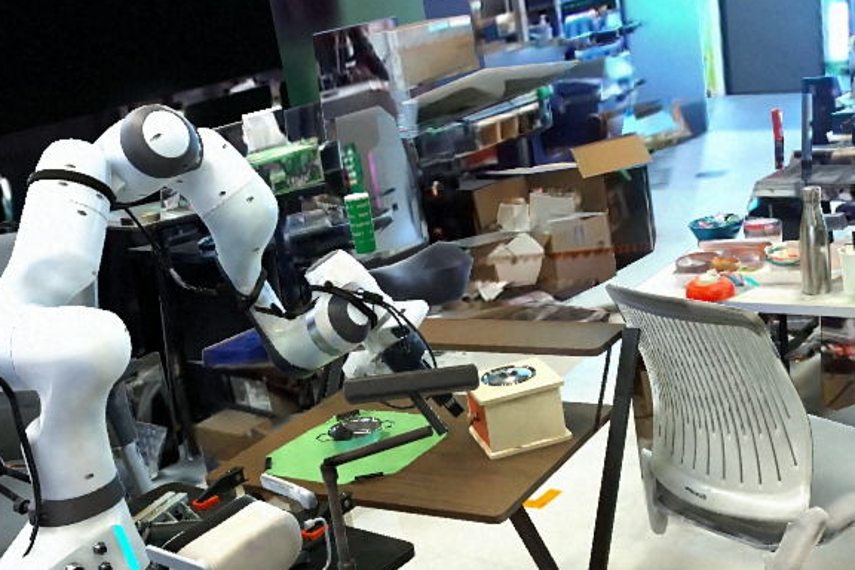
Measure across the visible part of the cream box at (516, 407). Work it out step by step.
True size ~ 16.8 cm
Edge pixels: (467, 420), (561, 396)
Size in pixels = sqrt((561 - 467)**2 + (420 - 396)**2) = 97 px
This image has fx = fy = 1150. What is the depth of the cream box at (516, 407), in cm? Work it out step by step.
Distance from the camera = focal length * true size / size in pixels = 1150 * 16.8 / 97 = 199.2 cm
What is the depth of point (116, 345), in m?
1.483
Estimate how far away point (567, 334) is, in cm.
215.6
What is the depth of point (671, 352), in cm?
211.3
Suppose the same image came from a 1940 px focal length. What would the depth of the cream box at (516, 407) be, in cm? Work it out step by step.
Distance from the camera = focal length * true size / size in pixels = 1940 * 16.8 / 97 = 336.0 cm
